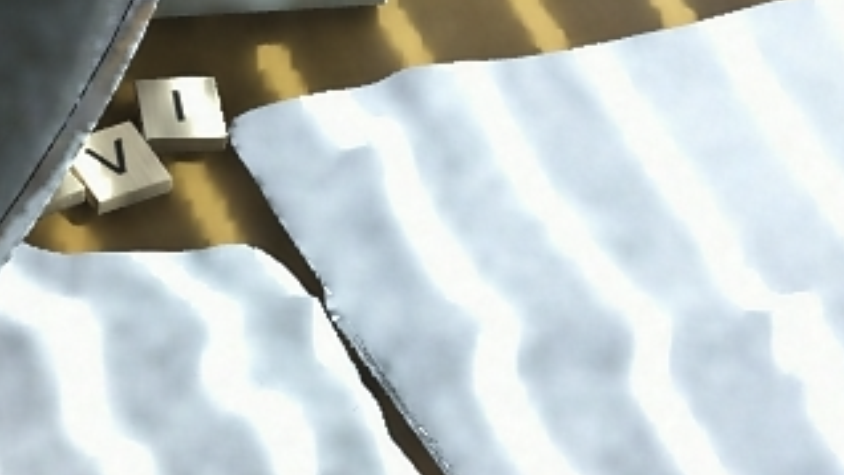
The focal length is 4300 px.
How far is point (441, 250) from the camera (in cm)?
91.5
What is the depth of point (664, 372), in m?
0.90
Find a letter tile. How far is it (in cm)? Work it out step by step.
Position in the image: (173, 107)
Edge pixels: (138, 116), (222, 113)
Size in pixels = sqrt((222 - 138)**2 + (116 - 113)**2) = 84 px
Physical size ~ 1.9 cm
Distance = focal length * physical size / size in pixels = 4300 * 1.9 / 84 = 97.3 cm
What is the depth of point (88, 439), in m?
0.87
